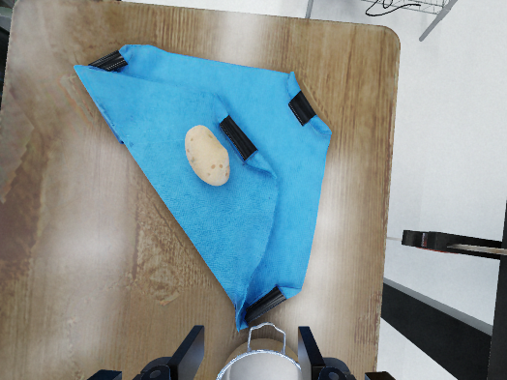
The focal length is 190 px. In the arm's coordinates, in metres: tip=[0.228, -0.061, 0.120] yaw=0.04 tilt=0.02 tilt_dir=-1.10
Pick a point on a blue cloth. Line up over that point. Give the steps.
Blue cloth: at (151, 88)
Where the gripper would land: (257, 294)
Gap right in the picture ≈ -0.116 m
Gap up in the picture ≈ 0.227 m
Picture right, in the arm's axes = (cos(yaw), sin(yaw)) = (cos(0.04), sin(0.04)) = (0.999, 0.040)
Picture up, in the arm's axes = (-sin(yaw), cos(yaw)) = (-0.040, 0.999)
Move = gap right × picture right + gap up × picture up = -0.116 × (0.999, 0.040) + 0.227 × (-0.040, 0.999) = (-0.125, 0.222) m
Goal = tip + move = (0.228, -0.061) + (-0.125, 0.222) = (0.103, 0.161) m
Distance to move = √((-0.125)² + 0.222²) = 0.255 m
Lined up before moving (within 0.02 m)? 0.255 ≥ 0.02, so no
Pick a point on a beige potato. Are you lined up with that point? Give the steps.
Beige potato: at (217, 173)
Where the gripper would land: (257, 294)
Gap right in the picture ≈ -0.035 m
Gap up in the picture ≈ 0.125 m
Picture right, in the arm's axes = (cos(yaw), sin(yaw)) = (cos(0.04), sin(0.04)) = (0.999, 0.040)
Picture up, in the arm's axes = (-sin(yaw), cos(yaw)) = (-0.040, 0.999)
Move = gap right × picture right + gap up × picture up = -0.035 × (0.999, 0.040) + 0.125 × (-0.040, 0.999) = (-0.040, 0.123) m
Goal = tip + move = (0.228, -0.061) + (-0.040, 0.123) = (0.188, 0.062) m
Distance to move = √((-0.040)² + 0.123²) = 0.129 m
Lined up (within 0.02 m)? 0.129 ≥ 0.02, so no
